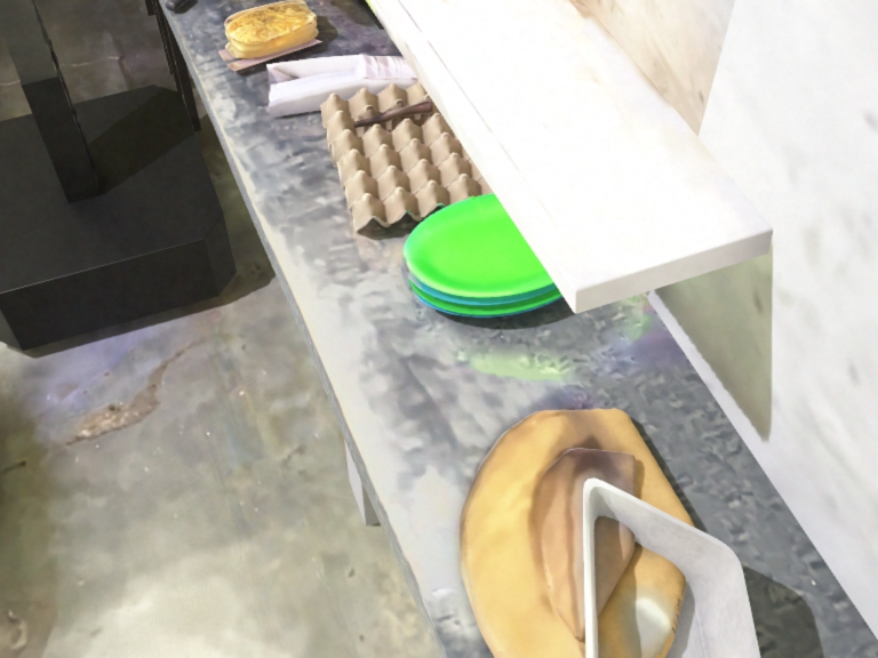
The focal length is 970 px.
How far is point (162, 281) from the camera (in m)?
2.315
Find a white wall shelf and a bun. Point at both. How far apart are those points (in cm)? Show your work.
White wall shelf: pixel (588, 120), depth ≈ 115.4 cm
Bun: pixel (272, 40), depth ≈ 167.7 cm
Offset across the image ≈ 50.0 cm
Depth offset = 167.7 - 115.4 = 52.3 cm
Straight-line distance = √(offset across the image² + depth offset²) = √(50.0² + 52.3²) = 72.4 cm
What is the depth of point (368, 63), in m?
1.615
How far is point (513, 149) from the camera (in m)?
1.130
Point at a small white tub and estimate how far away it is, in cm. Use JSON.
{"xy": [697, 632], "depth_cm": 106.5}
